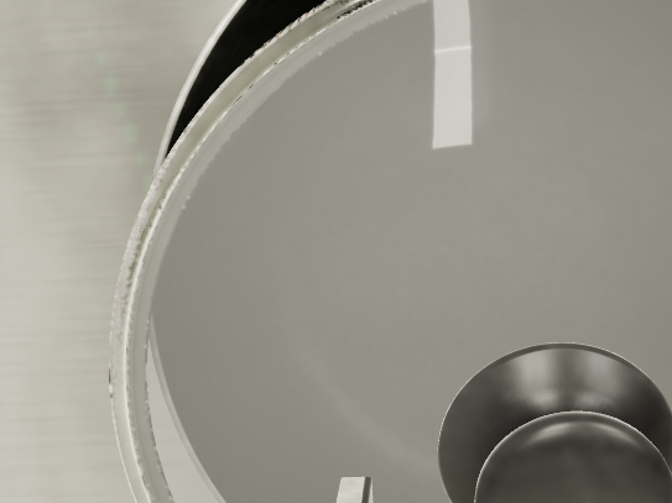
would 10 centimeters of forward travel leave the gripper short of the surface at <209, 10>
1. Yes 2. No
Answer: 1
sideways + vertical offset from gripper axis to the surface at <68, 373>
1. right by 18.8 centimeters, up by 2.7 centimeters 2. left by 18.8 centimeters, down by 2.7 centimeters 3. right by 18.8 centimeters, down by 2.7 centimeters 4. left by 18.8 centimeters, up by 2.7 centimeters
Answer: 2
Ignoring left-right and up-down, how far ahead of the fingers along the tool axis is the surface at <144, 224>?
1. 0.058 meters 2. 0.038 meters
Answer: 2
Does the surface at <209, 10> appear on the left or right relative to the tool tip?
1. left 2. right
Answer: 1
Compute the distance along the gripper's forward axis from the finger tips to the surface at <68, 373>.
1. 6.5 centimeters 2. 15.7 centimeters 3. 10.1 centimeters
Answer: 2
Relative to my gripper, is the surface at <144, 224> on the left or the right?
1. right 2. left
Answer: 2
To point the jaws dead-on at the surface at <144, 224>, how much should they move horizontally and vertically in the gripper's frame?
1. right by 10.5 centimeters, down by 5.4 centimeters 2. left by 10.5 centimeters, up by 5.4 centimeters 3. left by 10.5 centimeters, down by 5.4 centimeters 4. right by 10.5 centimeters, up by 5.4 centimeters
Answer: 2
